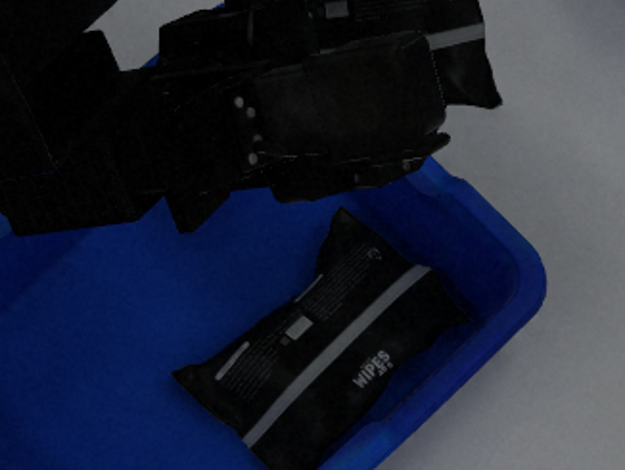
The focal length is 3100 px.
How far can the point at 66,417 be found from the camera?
164.5cm

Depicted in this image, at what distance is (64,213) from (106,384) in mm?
374

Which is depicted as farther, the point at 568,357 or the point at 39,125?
the point at 568,357

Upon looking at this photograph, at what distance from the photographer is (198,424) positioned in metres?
1.64

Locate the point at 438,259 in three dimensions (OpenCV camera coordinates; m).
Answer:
(0.067, 0.013, 1.659)

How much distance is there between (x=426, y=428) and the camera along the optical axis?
1644mm

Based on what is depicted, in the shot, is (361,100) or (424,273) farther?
(424,273)

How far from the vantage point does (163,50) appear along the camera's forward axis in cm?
136.5

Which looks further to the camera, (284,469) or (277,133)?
(284,469)

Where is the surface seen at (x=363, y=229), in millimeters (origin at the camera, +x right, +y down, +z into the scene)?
(27, -3, 1660)

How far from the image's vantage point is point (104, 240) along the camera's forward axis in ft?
5.52

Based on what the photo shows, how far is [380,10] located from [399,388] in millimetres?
267

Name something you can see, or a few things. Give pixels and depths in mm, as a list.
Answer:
- black packet (336, 348): 1620 mm

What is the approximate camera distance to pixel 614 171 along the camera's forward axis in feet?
5.58

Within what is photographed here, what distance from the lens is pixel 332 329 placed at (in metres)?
1.62

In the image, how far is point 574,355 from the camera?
165.9 centimetres

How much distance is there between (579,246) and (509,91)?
10.0 cm

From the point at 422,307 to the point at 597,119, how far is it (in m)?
0.16
